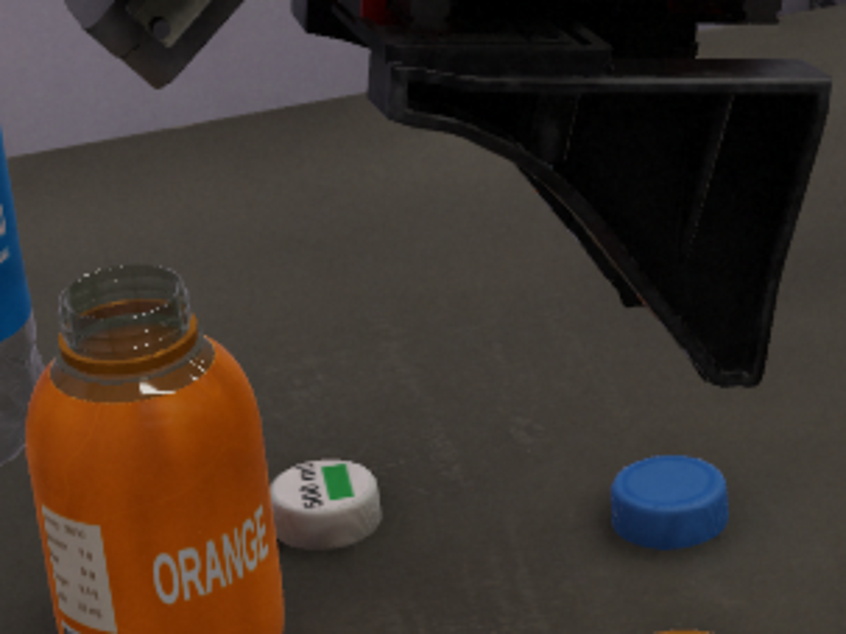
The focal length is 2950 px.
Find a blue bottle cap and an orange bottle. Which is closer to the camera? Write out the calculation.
Blue bottle cap: pixel (679, 484), depth: about 83.7 cm
Orange bottle: pixel (168, 400), depth: about 74.8 cm
Compare the depths: 74.8 < 83.7
Closer: orange bottle
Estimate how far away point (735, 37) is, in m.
1.145
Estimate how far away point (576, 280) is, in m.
0.983
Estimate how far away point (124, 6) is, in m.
0.661
